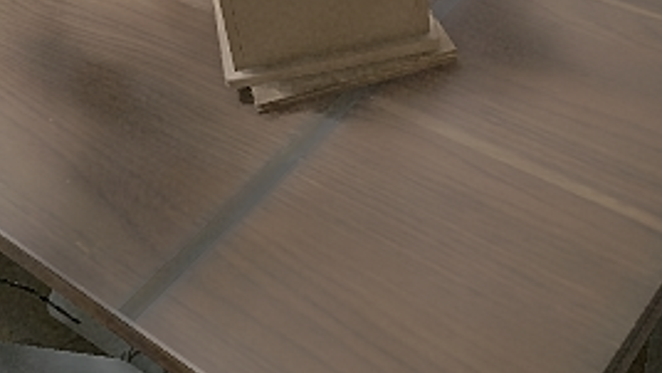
How much further from the camera does the spot at (102, 230) appear to be than the spot at (470, 342)? (in centimetres)
8.1 cm
which is nearer, the spot at (265, 295) or the wooden board at (272, 102)
The spot at (265, 295)
I'd like the distance from the camera to the spot at (470, 191). (in centimetres)
57.6 cm
Tell me the distance from the viewpoint to the spot at (534, 347). (in centimetres)
50.0 cm
